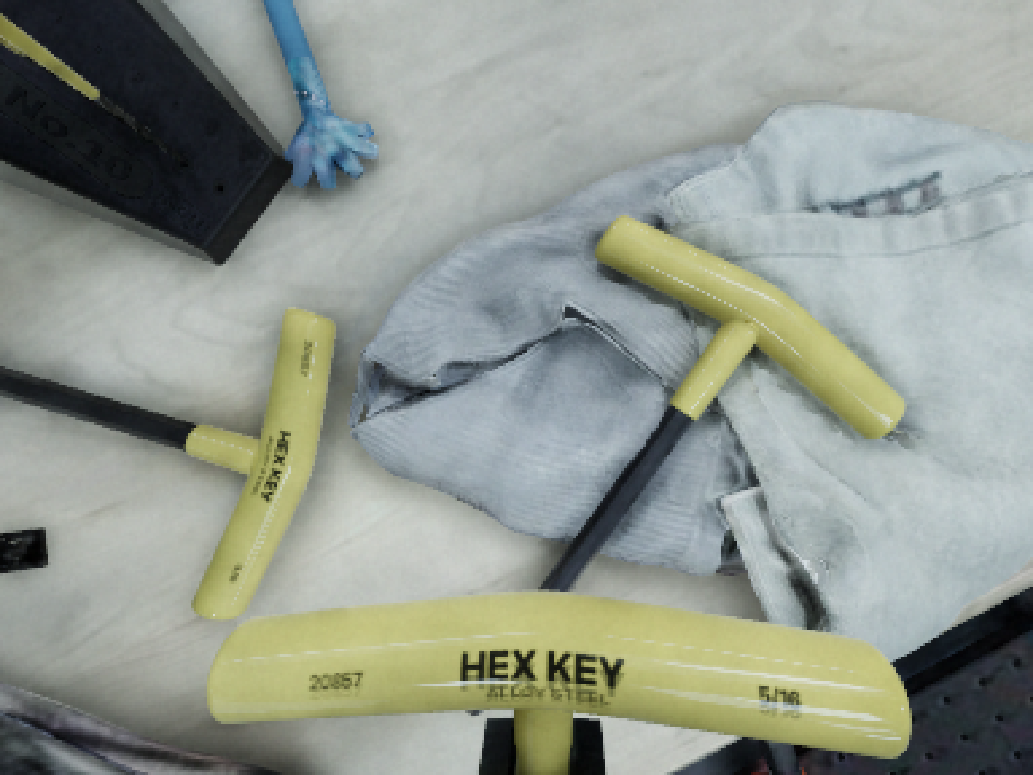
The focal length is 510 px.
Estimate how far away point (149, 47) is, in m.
0.203
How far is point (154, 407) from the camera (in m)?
0.223
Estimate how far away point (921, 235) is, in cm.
20.2
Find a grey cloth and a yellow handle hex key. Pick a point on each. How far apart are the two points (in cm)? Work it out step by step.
Grey cloth: pixel (517, 332), depth ≈ 19.8 cm
Yellow handle hex key: pixel (663, 668), depth ≈ 8.7 cm
Offset in the image plane ≈ 7.5 cm
Depth offset = 19.8 - 8.7 = 11.1 cm
Total distance = sqrt(offset in the image plane^2 + depth offset^2) = sqrt(7.5^2 + 11.1^2) = 13.4 cm
